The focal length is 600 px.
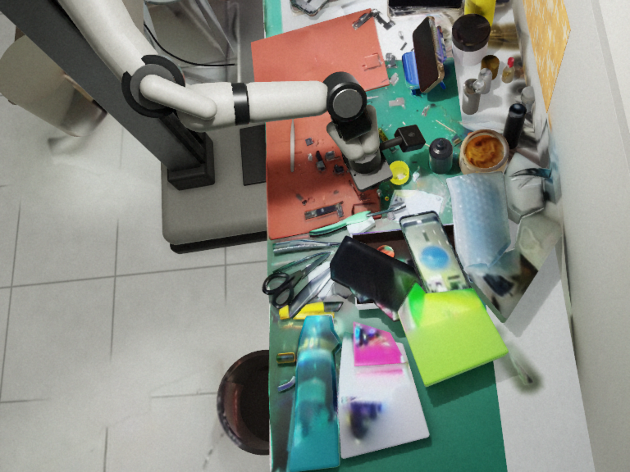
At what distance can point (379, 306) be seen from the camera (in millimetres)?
1054

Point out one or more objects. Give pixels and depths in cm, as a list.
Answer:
- bubble wrap pack [477, 211]: 107.1 cm
- teal container [317, 415]: 105.7 cm
- black block [371, 267]: 107.7 cm
- green box [448, 319]: 101.8 cm

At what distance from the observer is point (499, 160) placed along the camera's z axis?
1.096 metres

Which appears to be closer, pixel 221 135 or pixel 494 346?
pixel 494 346

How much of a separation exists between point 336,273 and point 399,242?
0.139 meters

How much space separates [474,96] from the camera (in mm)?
1112

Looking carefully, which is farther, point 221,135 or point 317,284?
point 221,135

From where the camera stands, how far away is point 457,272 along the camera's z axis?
1.050 metres

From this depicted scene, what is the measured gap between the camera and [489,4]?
45.11 inches

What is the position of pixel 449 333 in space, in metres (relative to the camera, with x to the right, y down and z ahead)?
(0.226, 0.163, 1.011)

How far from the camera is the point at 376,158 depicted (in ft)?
3.393

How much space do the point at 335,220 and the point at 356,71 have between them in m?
0.326

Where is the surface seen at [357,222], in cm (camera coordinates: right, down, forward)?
(8.0, -2.6, 114.3)

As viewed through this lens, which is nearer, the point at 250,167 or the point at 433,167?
the point at 433,167

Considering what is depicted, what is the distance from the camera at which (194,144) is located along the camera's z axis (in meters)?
1.789

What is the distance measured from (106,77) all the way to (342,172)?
59.5 centimetres

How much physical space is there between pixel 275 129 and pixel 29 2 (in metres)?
0.509

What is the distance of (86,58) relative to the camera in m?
1.282
